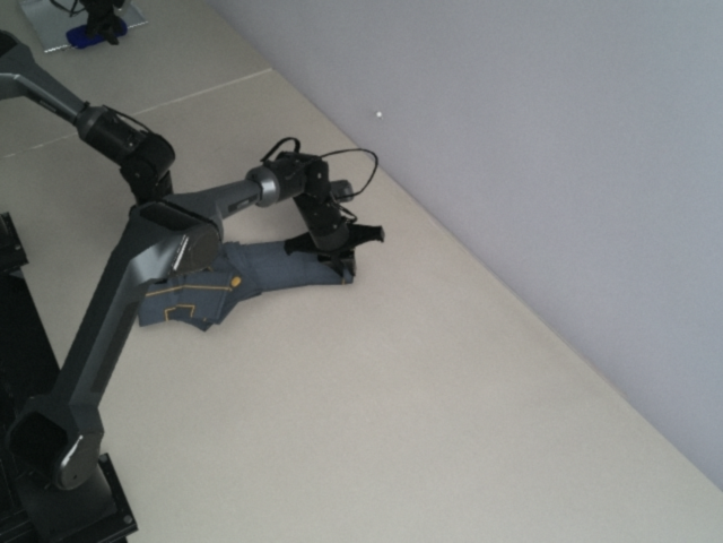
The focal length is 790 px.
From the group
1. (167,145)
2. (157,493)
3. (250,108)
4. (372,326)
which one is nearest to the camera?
(157,493)

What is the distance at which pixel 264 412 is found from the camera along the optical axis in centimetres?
112.6

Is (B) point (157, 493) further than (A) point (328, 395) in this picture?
No

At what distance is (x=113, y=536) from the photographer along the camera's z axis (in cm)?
96.6

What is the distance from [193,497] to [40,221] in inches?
27.70

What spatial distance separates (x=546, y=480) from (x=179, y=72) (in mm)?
1295

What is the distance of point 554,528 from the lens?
0.97 metres

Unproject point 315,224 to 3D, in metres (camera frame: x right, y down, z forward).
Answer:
(-0.069, -0.071, 1.190)

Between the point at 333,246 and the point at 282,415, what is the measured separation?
0.28 m

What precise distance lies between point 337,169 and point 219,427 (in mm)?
622

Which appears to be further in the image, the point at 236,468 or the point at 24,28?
the point at 24,28

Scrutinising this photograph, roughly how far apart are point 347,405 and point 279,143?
0.38 meters

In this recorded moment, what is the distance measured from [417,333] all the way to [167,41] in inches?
45.58

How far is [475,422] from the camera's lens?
1.09 meters

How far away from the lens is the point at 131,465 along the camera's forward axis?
1.07m

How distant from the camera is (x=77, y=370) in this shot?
892mm

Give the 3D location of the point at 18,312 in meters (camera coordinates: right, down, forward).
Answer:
(-1.034, 0.124, 2.370)

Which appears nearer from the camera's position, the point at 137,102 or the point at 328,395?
the point at 328,395

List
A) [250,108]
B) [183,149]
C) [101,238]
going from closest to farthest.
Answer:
[101,238]
[183,149]
[250,108]

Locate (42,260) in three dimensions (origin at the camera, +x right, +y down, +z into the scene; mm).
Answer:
(-566, -19, 1392)

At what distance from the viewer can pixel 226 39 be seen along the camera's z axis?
196.0cm

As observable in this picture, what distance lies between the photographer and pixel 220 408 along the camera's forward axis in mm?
1135

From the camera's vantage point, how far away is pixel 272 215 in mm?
1450
